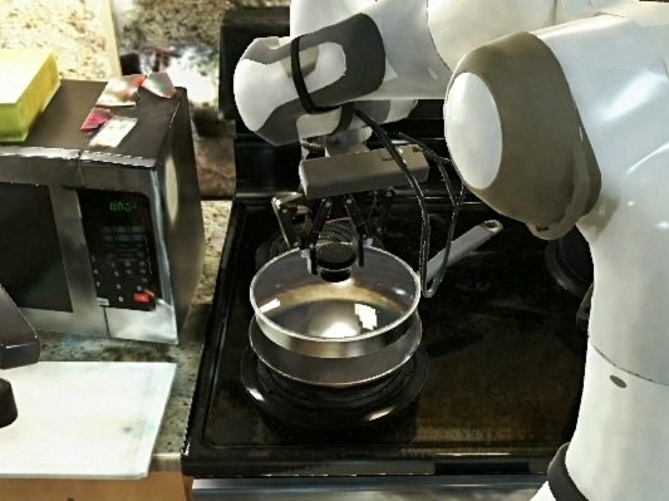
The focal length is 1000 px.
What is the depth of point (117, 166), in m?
1.216
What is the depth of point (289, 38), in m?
0.922
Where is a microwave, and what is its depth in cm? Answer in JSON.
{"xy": [39, 221], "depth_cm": 128.3}
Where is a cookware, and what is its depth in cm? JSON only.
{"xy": [316, 305], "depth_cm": 115.0}
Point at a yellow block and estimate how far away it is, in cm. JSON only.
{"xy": [18, 84], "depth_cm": 128.0}
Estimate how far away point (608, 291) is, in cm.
57.2
